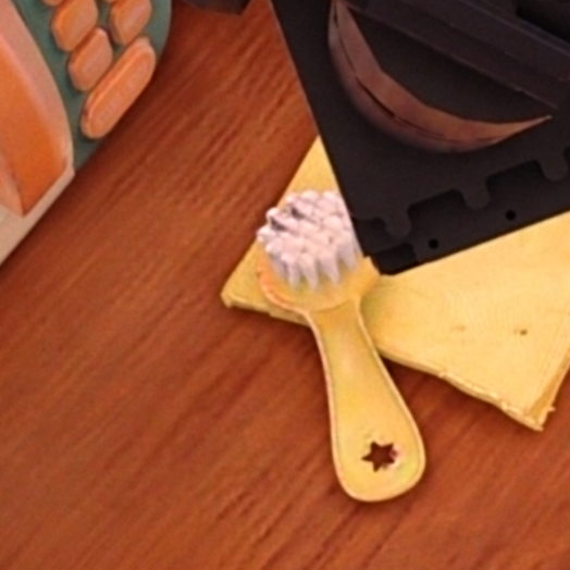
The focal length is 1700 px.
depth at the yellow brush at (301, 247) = 52 cm
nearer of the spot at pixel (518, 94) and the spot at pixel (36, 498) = the spot at pixel (518, 94)
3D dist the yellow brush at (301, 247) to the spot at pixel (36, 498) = 11 cm
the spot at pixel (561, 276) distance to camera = 53 cm
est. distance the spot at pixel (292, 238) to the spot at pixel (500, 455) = 9 cm
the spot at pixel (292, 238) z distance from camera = 52 cm
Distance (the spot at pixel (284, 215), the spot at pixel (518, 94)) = 23 cm
